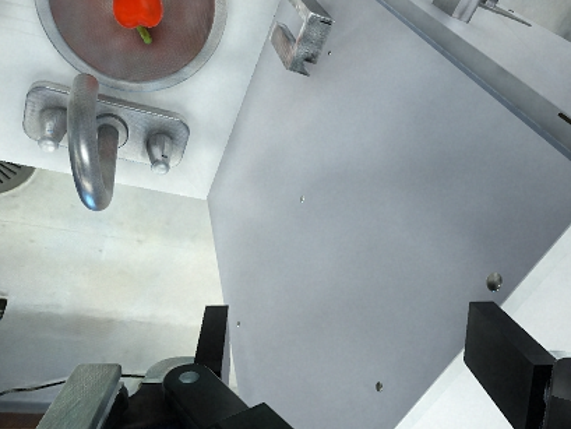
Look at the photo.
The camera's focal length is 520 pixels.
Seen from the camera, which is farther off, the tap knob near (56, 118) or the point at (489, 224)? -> The tap knob near (56, 118)
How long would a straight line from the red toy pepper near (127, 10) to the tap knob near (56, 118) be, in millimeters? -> Around 118 millimeters
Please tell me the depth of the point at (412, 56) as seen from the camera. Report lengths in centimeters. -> Around 26 centimeters
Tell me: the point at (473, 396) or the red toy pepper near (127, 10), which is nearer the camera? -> The point at (473, 396)
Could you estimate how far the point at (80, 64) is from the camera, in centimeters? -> Around 47 centimeters
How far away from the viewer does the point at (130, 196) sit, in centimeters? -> Around 109 centimeters
